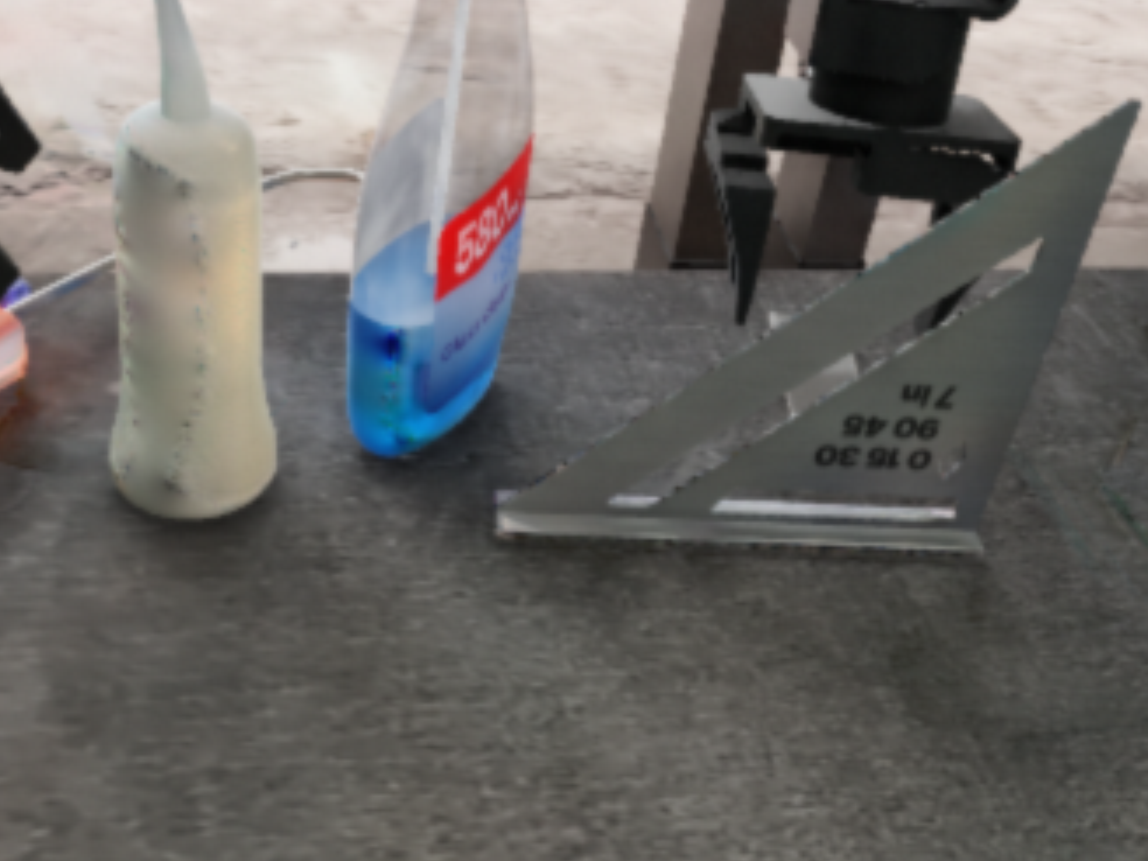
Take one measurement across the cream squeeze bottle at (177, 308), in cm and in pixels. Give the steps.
True size ≈ 4.9 cm
Endpoints: (119, 308), (262, 308)
Size in the image = 262 − 119 = 143 px
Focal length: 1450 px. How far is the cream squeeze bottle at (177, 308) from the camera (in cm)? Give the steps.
Distance from the camera = focal length × true size ÷ size in the image = 1450 × 4.9 ÷ 143 = 49.7 cm
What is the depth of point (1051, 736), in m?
0.489
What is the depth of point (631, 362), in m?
0.642
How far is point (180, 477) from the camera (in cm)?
52.5
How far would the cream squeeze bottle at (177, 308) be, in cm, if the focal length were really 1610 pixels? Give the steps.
Distance from the camera = focal length × true size ÷ size in the image = 1610 × 4.9 ÷ 143 = 55.2 cm
